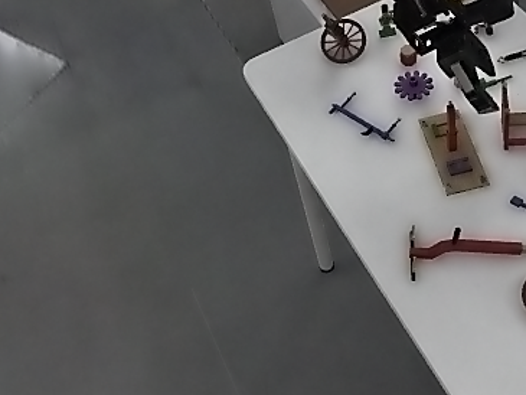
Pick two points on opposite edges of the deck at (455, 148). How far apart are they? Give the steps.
True size ≈ 8.3 cm
Edges: (433, 158), (472, 142)
Size in the image = √((472 - 433)² + (158 - 142)²) = 42 px
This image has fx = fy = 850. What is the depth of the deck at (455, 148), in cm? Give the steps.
Depth = focal length × true size / size in the image = 850 × 8.3 / 42 = 168.0 cm
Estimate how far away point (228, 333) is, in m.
2.371
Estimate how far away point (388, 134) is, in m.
1.679
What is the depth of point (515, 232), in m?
1.492
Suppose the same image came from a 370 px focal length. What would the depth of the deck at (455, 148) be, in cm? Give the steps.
Depth = focal length × true size / size in the image = 370 × 8.3 / 42 = 73.1 cm
